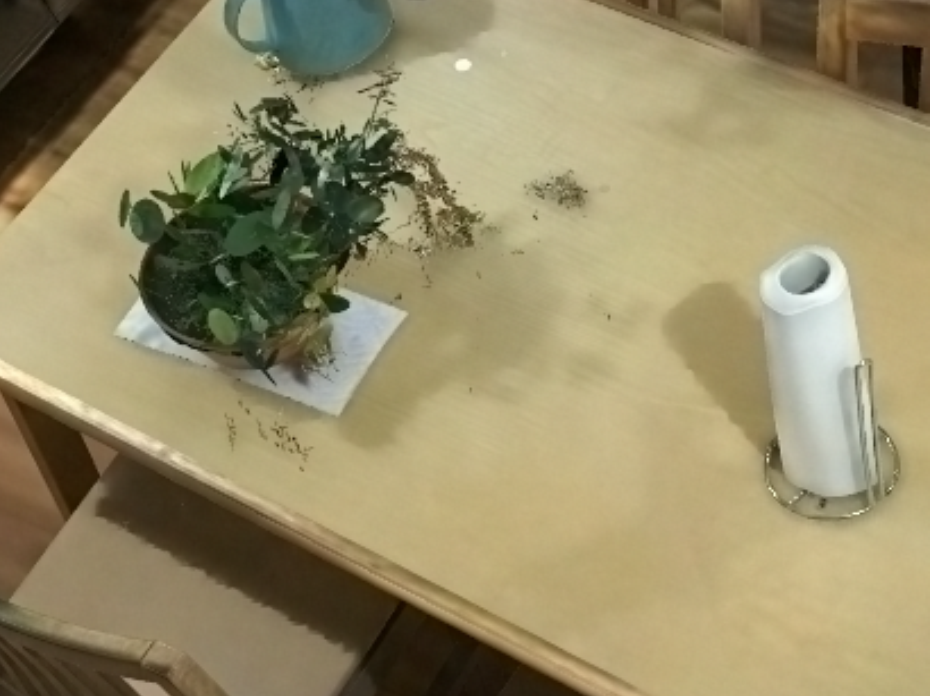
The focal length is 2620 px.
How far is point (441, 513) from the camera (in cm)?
256.7
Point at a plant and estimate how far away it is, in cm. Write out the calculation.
Pixel: (259, 277)
Opposite edges: (161, 328), (407, 142)
Size in pixels = √((407 − 161)² + (328 − 142)²) = 308 px
Actual size ≈ 31.4 cm
Depth = focal length × actual size ÷ size in pixels = 2620 × 31.4 ÷ 308 = 267.1 cm
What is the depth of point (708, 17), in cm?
389.7
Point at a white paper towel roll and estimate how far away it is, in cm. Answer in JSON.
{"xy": [826, 438], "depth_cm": 241.9}
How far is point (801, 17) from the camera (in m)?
3.863
